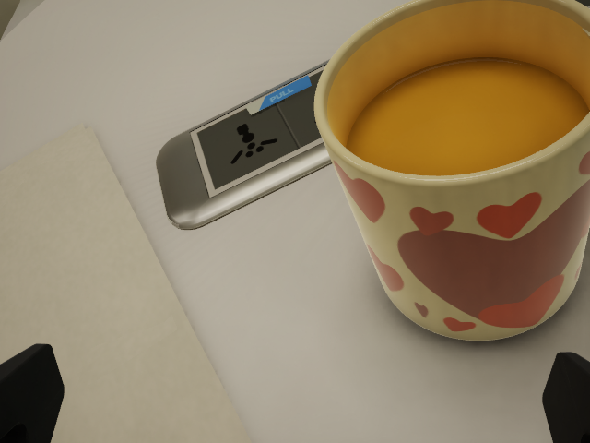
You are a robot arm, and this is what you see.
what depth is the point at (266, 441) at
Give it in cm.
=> approx. 20.4 centimeters
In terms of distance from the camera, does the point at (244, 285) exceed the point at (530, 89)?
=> yep
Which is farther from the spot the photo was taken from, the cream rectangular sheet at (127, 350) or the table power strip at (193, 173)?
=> the table power strip
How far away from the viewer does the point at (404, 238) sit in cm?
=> approx. 15.5 centimeters
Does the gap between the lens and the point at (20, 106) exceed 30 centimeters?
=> yep
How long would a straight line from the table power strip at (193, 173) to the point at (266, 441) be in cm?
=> approx. 15.7 centimeters
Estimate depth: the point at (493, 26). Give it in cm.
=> approx. 17.4 centimeters
